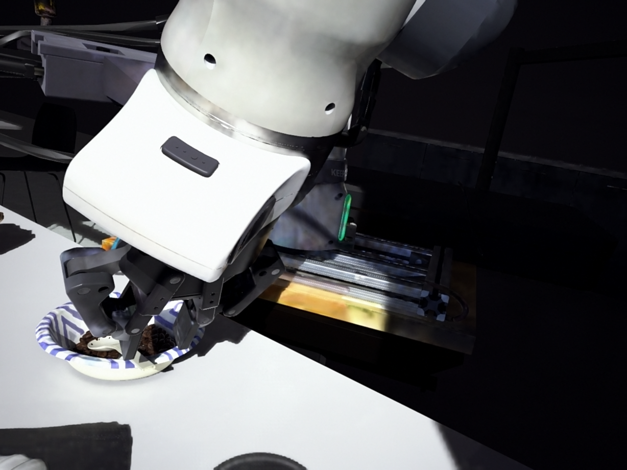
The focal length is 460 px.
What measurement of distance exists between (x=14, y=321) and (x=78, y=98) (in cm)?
35.6

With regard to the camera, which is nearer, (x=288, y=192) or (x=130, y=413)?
(x=288, y=192)

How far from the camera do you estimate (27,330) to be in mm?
477

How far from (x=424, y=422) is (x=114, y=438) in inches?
10.57

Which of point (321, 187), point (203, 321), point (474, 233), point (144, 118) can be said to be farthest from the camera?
point (474, 233)

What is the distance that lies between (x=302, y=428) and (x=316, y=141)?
29.1 cm

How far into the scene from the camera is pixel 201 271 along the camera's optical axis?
164mm

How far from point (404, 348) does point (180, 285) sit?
439 mm

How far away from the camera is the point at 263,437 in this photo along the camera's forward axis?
380 millimetres

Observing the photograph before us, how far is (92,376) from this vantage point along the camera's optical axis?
41.2 centimetres

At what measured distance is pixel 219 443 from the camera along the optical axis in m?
0.366

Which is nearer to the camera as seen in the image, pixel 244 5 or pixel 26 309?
pixel 244 5

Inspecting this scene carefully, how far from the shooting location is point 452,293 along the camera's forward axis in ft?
2.063

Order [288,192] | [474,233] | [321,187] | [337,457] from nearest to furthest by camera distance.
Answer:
[288,192] < [337,457] < [321,187] < [474,233]

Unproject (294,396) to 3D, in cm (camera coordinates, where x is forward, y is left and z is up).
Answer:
(44.0, 1.8, -15.4)

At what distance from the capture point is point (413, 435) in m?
0.412

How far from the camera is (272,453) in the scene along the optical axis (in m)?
0.364

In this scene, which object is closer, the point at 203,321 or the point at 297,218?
the point at 203,321

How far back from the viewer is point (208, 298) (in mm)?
299

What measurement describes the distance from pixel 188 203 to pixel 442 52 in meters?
0.167

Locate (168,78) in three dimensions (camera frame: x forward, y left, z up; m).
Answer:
(0.181, 0.056, 0.061)

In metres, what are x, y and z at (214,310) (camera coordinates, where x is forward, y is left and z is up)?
(0.321, 0.069, -0.052)

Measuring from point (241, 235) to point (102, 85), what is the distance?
0.141 m
